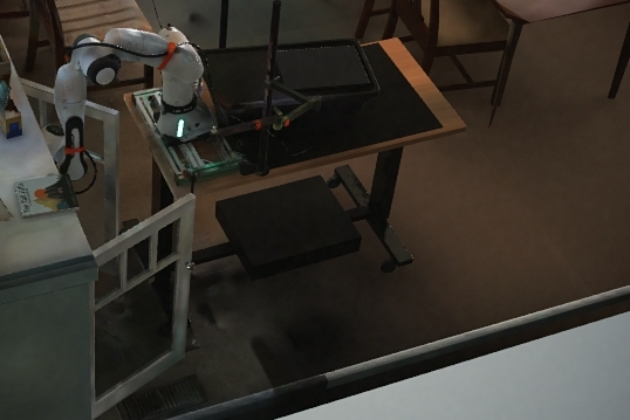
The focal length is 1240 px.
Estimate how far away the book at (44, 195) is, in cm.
393.8
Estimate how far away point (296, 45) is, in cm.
475.3
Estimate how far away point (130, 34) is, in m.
4.21
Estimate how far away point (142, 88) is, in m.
6.16
